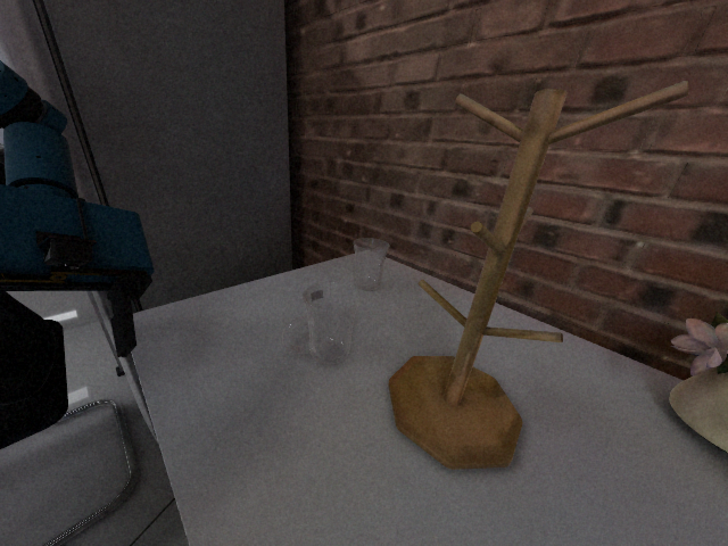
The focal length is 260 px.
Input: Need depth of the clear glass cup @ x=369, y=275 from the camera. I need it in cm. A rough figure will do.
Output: 58
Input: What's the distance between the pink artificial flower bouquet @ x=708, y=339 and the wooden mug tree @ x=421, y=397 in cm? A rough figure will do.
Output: 34
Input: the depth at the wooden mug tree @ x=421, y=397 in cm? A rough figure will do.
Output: 34
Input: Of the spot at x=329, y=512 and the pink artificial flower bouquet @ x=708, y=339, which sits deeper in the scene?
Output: pink artificial flower bouquet @ x=708, y=339
